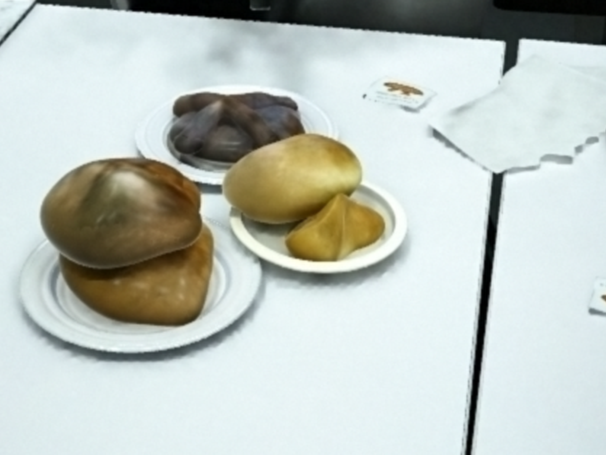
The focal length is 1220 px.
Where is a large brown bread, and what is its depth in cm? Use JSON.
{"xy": [83, 230], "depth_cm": 89.5}
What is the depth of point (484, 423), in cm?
81.8
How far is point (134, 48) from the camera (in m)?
1.347
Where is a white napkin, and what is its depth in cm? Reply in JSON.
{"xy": [525, 114], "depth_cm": 118.5}
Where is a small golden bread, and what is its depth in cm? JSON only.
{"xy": [289, 179], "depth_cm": 98.2}
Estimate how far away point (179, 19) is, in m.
1.412
